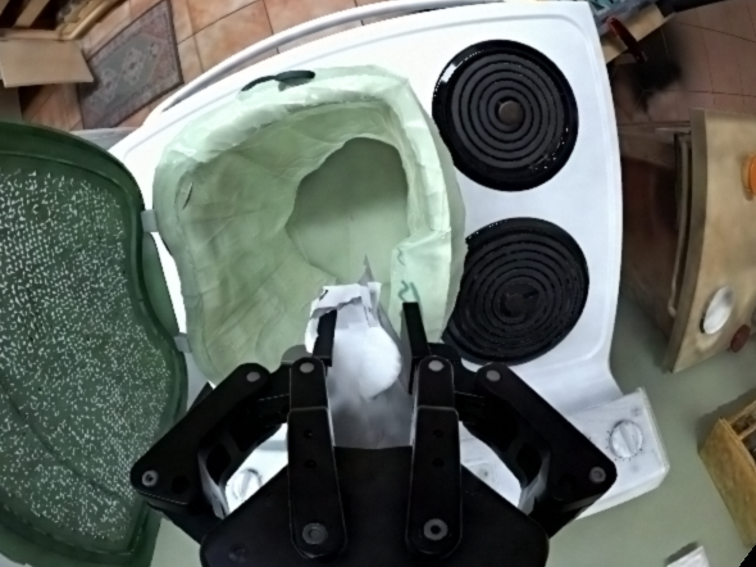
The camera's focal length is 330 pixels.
Depth to the stove knob near (631, 439), please.
[A] 1519 mm [B] 289 mm [C] 503 mm [D] 874 mm
B

Find the gripper displacement, left-right and up-down in the camera view, that aligns it with the stove knob near (631, 439).
[A] right by 343 mm, down by 242 mm [B] left by 343 mm, up by 242 mm [C] left by 343 mm, down by 242 mm [D] right by 343 mm, up by 242 mm
A

